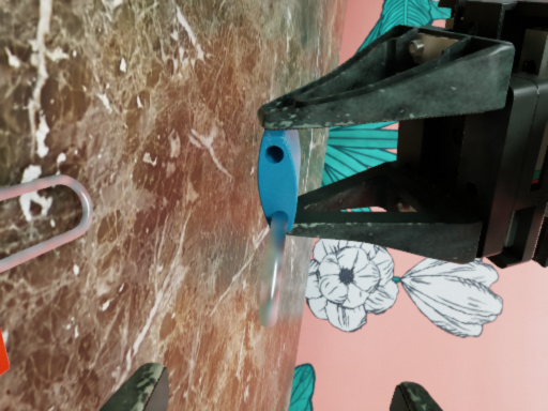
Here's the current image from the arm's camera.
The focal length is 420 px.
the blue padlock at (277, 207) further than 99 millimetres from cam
Yes

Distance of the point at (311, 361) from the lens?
~591 millimetres

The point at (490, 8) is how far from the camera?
~143 millimetres

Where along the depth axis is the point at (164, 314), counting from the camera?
~256 millimetres

